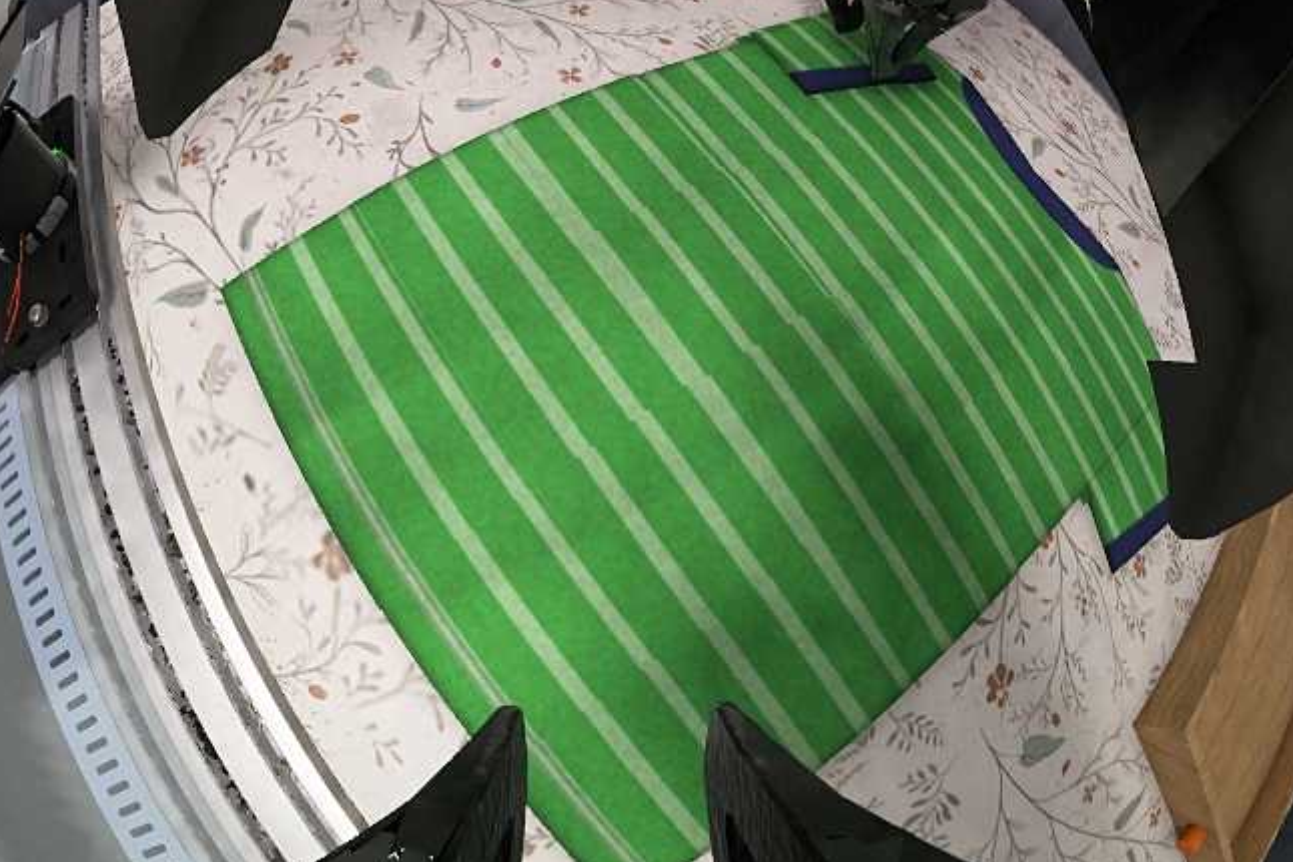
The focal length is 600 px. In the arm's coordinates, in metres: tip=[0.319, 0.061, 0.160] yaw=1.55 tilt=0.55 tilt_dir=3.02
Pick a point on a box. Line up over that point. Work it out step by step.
Box: pixel (1189, 688)
Spot straight below the gripper: (585, 650)
Gap right in the image ≈ 0.319 m
Gap up in the image ≈ -0.068 m
Image right, in the arm's axes = (cos(yaw), sin(yaw)) = (cos(1.55), sin(1.55)) = (0.021, 1.000)
Image up, in the arm's axes = (-sin(yaw), cos(yaw)) = (-1.000, 0.021)
Move = gap right · image right + gap up · image up = 0.319 · (0.021, 1.000) + (-0.068) · (-1.000, 0.021) = (0.075, 0.318) m
New position = tip + move = (0.319, 0.061) + (0.075, 0.318) = (0.394, 0.379) m
Distance to move = √(0.075² + 0.318²) = 0.327 m
Lined up before the move (within 0.02 m)? 0.327 ≥ 0.02, so no
